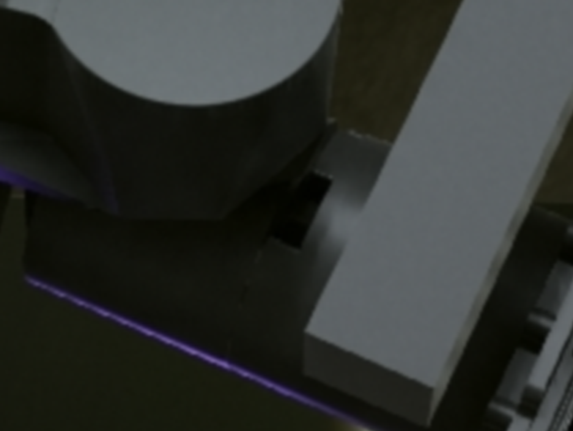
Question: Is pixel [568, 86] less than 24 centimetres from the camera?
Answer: nope

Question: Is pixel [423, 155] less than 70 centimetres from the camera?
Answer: yep

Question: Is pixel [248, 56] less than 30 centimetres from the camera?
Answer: nope

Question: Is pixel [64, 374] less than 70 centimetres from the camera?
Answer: nope

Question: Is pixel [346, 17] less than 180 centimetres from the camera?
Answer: nope

